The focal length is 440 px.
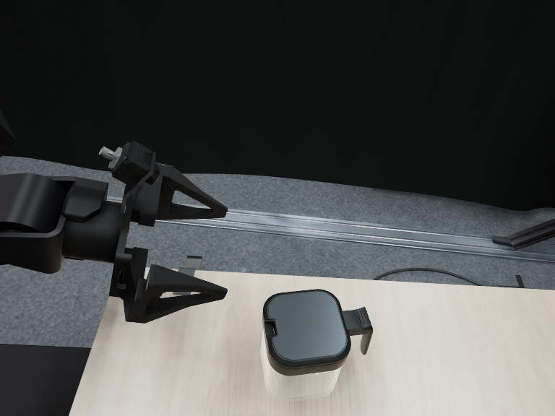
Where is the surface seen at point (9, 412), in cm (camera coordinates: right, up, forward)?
(-46.3, -35.2, 75.9)

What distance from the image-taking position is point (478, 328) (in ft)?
1.65

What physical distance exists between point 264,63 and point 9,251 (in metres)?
1.11

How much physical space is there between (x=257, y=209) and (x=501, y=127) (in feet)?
2.70

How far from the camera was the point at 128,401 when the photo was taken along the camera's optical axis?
16.58 inches

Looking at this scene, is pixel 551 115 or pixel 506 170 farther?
pixel 506 170

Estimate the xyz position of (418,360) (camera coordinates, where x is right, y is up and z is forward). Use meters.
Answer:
(0.151, -0.162, 0.470)

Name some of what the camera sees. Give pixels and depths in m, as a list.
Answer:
- jar (317,353): 0.374 m

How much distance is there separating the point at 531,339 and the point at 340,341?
260 millimetres

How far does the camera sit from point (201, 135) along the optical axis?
149.7 cm

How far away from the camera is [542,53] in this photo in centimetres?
123.8

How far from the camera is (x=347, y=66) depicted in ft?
4.35

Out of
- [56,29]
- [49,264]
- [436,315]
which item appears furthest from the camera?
[56,29]

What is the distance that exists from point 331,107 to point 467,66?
41.7cm

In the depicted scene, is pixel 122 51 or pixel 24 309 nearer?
pixel 24 309

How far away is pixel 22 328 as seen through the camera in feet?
3.70

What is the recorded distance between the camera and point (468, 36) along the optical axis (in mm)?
1244

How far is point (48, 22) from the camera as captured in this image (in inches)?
49.73
